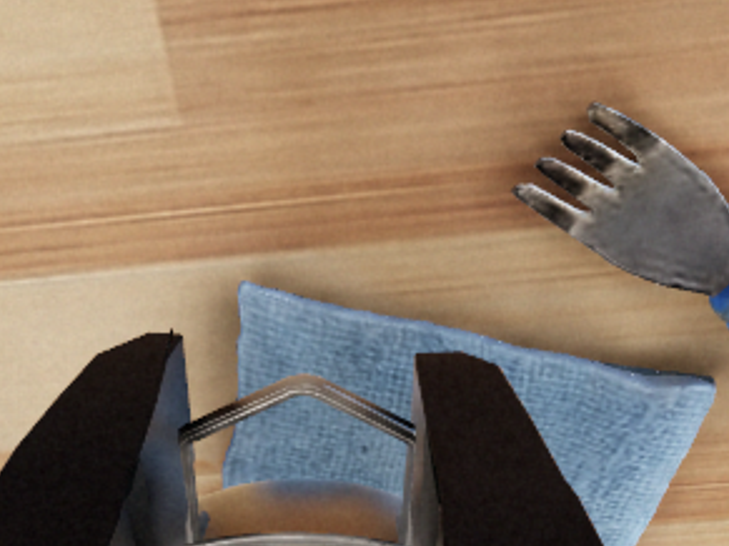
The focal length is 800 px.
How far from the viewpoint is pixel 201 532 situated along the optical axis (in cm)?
12.3

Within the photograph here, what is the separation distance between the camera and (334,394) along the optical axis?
0.11 meters

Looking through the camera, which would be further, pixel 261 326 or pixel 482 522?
pixel 261 326

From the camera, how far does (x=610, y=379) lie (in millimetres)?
179

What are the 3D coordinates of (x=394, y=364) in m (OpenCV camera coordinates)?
(0.007, 0.020, 0.176)

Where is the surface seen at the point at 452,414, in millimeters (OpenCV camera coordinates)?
(11, 18, 99)

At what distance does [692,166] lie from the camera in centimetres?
15.6

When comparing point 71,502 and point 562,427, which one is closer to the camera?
point 71,502

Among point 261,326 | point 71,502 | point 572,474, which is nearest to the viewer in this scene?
point 71,502

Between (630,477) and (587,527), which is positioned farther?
(630,477)

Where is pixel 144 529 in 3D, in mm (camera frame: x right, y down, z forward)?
(-25, 29, 89)

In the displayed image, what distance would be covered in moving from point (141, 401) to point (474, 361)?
0.04 metres

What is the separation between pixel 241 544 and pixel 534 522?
0.178ft

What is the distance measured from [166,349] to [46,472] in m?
0.03

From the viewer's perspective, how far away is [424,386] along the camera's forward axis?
0.10 meters

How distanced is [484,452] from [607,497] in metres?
0.12

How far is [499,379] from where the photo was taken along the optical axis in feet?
0.35

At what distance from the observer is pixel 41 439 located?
0.09 meters

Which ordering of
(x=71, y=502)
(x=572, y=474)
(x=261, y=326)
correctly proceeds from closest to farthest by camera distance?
(x=71, y=502) → (x=261, y=326) → (x=572, y=474)

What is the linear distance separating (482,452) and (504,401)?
0.42 inches

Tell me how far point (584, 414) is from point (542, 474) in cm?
10.1

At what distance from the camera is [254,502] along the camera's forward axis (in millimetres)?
132

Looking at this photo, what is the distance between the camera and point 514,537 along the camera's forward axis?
0.08 m
